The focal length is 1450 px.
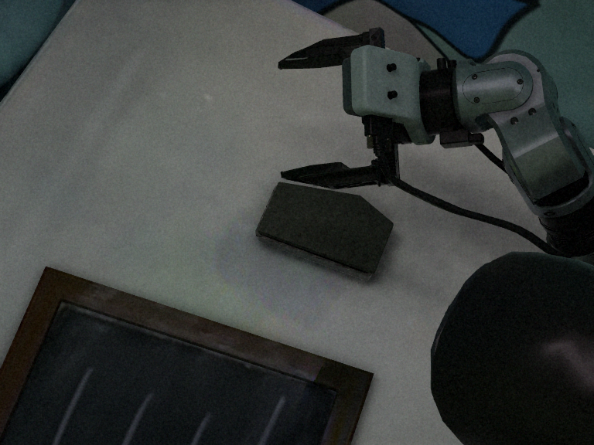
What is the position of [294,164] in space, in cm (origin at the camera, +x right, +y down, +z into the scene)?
(-0.2, -5.2, 131.5)

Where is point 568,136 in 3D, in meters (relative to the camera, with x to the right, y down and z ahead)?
(0.193, -0.061, 1.031)

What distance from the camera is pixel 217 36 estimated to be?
1.367m

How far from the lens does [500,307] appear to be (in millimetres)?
707

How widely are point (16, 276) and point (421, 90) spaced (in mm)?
415

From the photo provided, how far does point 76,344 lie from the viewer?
1.238 meters

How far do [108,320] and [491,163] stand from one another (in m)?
0.373

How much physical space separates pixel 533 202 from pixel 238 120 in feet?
1.198

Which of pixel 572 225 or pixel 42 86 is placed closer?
pixel 572 225

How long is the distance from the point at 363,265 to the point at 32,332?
28.8cm

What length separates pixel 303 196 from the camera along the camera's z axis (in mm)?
1270

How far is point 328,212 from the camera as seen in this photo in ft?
4.148

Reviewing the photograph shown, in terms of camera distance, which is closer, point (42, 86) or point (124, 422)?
point (124, 422)

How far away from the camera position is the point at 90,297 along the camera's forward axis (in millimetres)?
1252

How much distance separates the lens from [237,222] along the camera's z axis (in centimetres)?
129.1

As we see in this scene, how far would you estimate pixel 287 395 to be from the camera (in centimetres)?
122.4

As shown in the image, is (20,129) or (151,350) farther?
(20,129)
